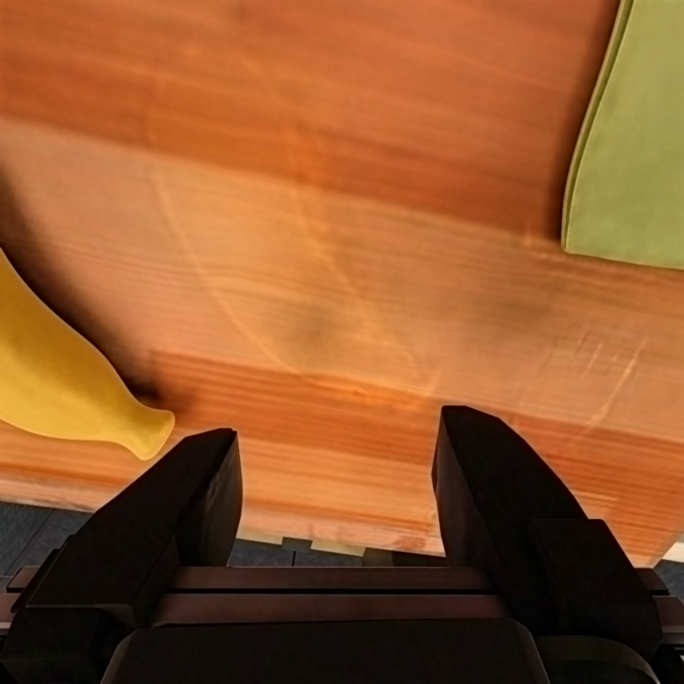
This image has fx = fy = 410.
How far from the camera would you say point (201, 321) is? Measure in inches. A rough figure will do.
5 inches
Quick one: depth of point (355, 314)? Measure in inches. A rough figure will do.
5 inches
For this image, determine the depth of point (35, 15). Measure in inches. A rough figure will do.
4 inches
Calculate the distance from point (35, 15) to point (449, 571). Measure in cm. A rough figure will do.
14 centimetres
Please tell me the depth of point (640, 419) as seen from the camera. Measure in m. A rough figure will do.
0.15 metres
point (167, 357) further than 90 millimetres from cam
yes
